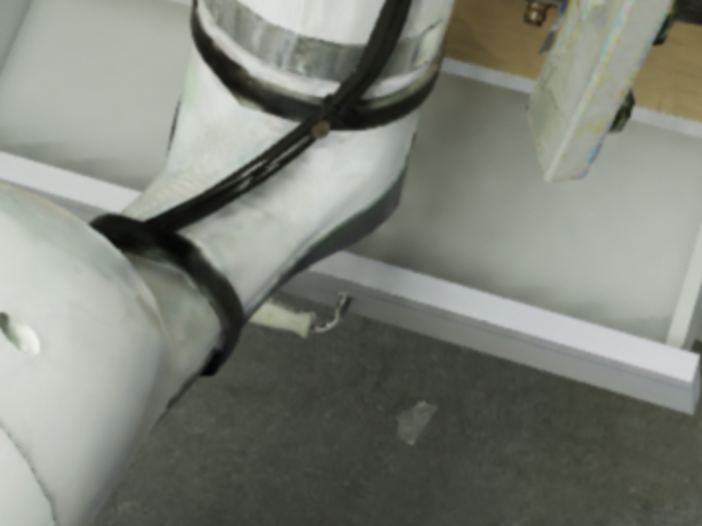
1. Depth of the spot at (18, 321) from the viewer?
It's roughly 38.2 centimetres from the lens.
2. Tell me how far into the scene the spot at (198, 260) sits, measured from the camera.
Roughly 54.5 centimetres from the viewpoint.
3. What's the length of the vector from the spot at (532, 347) to the spot at (18, 309)?
Estimated: 63.0 centimetres.
4. Distance of the spot at (386, 12) from the lens?
The camera is 52.4 centimetres from the spot at (386, 12).
5. Is the spot at (532, 347) out past 180 centimetres from the camera? (yes/no)
no
